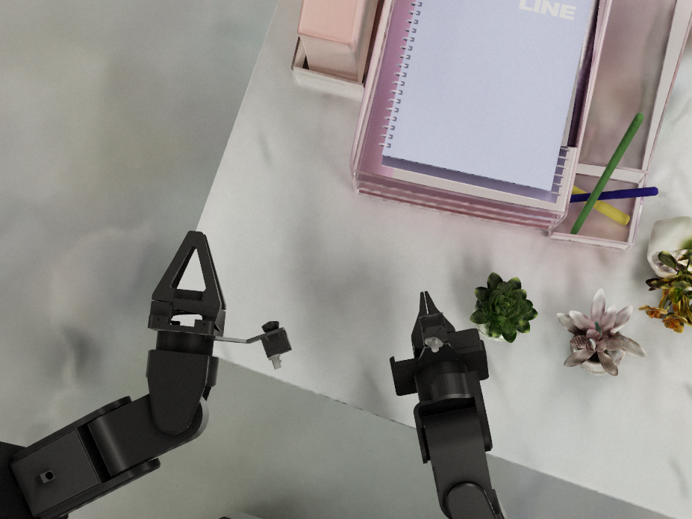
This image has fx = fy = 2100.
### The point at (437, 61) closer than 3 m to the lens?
Yep

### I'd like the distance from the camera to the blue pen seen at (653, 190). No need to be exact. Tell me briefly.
2.3 m from the camera.

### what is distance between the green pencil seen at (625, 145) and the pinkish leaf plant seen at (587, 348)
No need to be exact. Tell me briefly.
Around 0.2 m, point to point.

